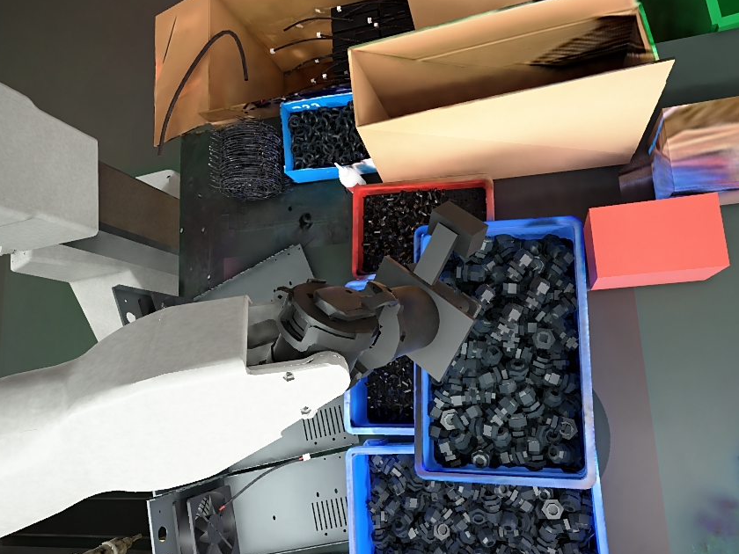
> Work out how far the grey panel @ x=290, y=528 is from the camera's viewpoint.
757 millimeters.
> Please tell me the depth of the red box @ x=616, y=233 as seen from the camera.
610 millimeters.
> hey which is further back, pixel x=281, y=171 or pixel x=513, y=457
Pixel x=281, y=171.
